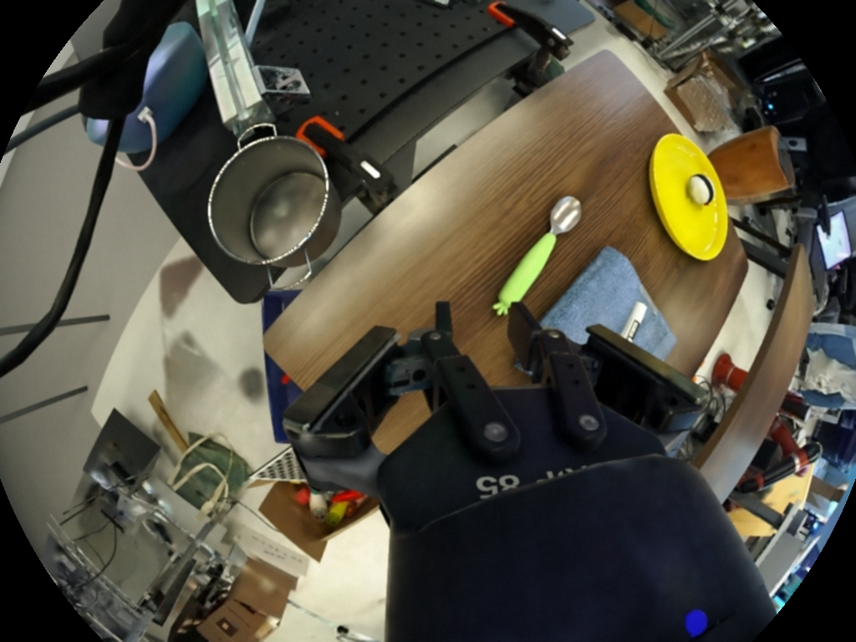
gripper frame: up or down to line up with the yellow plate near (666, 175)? Up.
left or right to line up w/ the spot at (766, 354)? Right.
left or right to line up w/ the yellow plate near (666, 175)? Right.
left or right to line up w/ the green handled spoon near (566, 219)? Right.
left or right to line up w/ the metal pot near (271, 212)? Left.
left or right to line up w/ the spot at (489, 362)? Right.
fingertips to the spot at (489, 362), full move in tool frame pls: 1.4 inches to the right, 4.0 inches down, 4.2 inches forward.
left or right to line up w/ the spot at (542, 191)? Right.
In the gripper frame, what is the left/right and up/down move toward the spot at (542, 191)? 3.7 inches to the right, 2.6 inches up.
